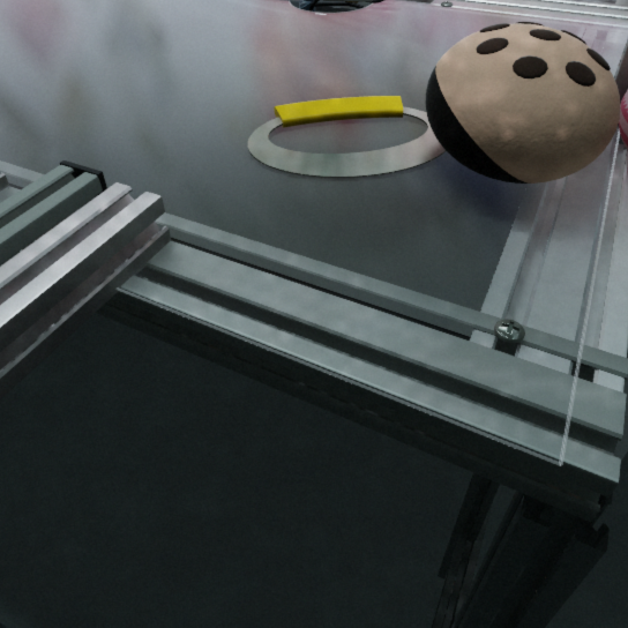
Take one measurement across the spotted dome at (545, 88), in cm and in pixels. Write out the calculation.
True size ≈ 8.6 cm
Opposite edges: (545, 26), (545, 182)
Size in the image = 182 − 26 = 156 px
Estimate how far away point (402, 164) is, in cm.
33.9
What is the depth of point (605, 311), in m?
0.247
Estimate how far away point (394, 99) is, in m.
0.396
